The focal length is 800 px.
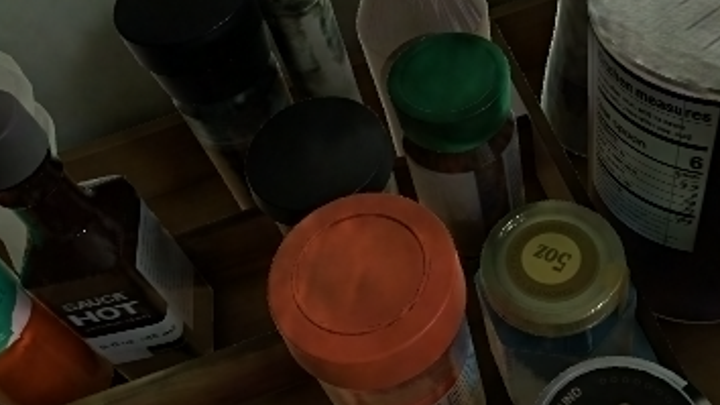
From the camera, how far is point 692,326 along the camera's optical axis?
314mm

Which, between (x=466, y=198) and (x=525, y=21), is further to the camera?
(x=525, y=21)

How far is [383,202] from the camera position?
24.1 cm

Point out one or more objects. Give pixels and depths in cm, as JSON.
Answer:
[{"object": "jar", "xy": [420, 389], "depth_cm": 24.0}, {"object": "dark sauce bottle", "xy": [133, 263], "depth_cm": 29.5}]

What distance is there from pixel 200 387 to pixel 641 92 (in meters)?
0.201

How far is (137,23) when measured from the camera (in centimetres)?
28.8

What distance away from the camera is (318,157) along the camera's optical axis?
0.271 metres

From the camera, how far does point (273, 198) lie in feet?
0.871

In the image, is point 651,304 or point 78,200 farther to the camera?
point 651,304

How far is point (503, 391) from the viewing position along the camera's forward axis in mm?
318

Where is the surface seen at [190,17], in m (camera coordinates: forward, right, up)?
(0.284, -0.059, 0.065)

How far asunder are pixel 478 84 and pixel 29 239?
0.531ft

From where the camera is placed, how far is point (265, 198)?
266mm

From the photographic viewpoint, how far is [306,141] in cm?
27.6

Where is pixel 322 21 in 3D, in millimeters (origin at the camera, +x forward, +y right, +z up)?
(292, -13, 66)

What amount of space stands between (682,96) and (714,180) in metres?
0.037

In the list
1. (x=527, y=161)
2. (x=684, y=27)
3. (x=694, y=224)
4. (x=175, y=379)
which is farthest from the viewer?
(x=527, y=161)

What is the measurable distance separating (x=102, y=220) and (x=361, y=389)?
11.7 cm
